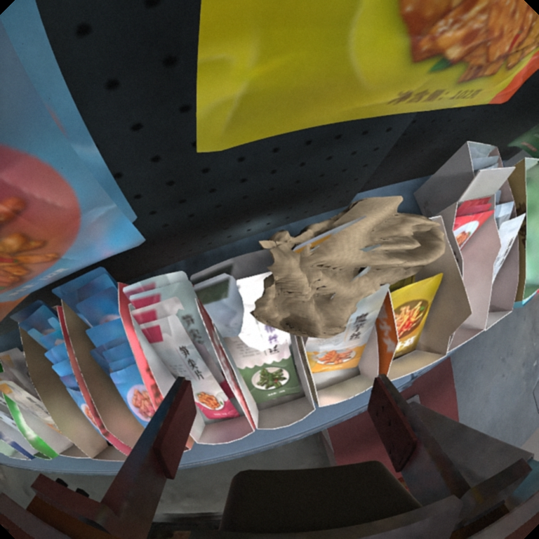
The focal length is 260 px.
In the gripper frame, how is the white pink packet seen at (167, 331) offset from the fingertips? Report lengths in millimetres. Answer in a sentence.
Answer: Using the gripper's own axes, the move from the fingertips to the white pink packet seen at (167, 331) is 100mm to the left, 18mm down and 107mm forward.
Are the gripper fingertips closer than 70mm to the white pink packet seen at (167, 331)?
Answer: no
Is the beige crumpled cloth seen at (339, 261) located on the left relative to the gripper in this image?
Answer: no
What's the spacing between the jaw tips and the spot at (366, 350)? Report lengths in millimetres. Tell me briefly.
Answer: approx 189mm
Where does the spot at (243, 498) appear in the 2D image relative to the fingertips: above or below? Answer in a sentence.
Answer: In the 2D image, the spot at (243, 498) is below the fingertips.
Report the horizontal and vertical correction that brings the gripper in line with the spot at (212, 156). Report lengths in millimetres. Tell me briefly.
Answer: 42mm to the left and 121mm up in the tool frame.
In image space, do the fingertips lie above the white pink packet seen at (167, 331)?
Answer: No.
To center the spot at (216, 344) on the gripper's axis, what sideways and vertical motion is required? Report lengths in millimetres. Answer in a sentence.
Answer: The alignment correction needed for the spot at (216, 344) in the end effector's frame is 55mm to the left and 31mm down.
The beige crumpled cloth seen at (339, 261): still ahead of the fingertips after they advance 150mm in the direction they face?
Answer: no
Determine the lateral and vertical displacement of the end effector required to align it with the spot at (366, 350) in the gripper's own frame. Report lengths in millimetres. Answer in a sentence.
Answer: The sideways and vertical offset from the gripper's axis to the spot at (366, 350) is 103mm to the right and 61mm down.
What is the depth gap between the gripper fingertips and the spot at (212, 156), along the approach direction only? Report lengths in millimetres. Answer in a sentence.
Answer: The spot at (212, 156) is 62mm ahead.
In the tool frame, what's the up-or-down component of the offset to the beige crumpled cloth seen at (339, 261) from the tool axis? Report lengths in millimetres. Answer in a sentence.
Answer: Move 52mm up.
